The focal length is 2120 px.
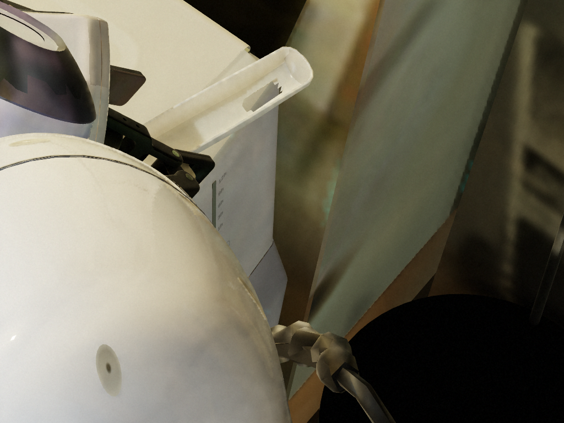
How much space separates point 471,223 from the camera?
196.9 cm

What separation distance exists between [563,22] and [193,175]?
2.155 feet

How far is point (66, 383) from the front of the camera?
516 mm

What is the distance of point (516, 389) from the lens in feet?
6.294

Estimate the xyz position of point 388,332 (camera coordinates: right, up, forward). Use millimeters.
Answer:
(97, -111, 1935)

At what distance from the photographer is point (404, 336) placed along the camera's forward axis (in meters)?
1.935

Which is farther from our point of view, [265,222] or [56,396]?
[265,222]

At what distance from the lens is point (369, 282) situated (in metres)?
1.868

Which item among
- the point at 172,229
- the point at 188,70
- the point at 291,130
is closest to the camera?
the point at 172,229

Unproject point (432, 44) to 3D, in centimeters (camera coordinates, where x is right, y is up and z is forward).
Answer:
(11.0, 12.2, 154.9)

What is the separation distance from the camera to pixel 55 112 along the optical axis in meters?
0.831

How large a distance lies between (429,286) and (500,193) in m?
0.495

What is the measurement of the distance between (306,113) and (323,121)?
15 millimetres

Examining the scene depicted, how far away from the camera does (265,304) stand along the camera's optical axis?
4.688ft

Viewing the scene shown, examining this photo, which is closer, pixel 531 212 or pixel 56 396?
pixel 56 396

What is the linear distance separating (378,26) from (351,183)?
226 mm

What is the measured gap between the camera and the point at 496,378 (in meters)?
1.922

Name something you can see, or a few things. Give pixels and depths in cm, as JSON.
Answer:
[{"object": "white dustpan", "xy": [200, 119], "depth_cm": 118.1}]
